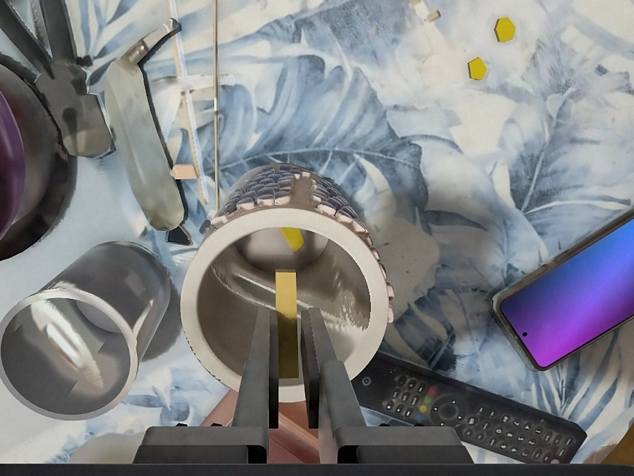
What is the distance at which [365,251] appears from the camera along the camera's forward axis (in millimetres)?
212

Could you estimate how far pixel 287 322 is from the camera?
0.196 meters

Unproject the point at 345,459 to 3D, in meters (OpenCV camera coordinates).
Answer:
(0.006, 0.047, 0.109)

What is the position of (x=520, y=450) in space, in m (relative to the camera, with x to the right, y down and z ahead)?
(0.162, 0.170, 0.420)

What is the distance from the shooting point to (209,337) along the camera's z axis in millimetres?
225

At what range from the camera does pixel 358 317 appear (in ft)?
0.791

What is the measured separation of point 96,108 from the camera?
12.46 inches

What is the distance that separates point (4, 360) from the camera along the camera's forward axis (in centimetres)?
26.9

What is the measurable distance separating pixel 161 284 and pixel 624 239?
34.3 centimetres

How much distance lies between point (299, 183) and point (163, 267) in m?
0.150

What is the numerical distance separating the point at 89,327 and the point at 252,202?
0.736 ft

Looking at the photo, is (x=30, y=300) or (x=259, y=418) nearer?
(x=259, y=418)

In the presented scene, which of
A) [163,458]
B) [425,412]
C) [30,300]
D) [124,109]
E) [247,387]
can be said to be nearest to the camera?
[163,458]

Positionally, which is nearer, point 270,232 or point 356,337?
point 356,337

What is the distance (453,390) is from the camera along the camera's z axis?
0.399 m

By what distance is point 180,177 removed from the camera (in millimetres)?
345

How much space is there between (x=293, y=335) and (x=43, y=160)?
0.225 metres
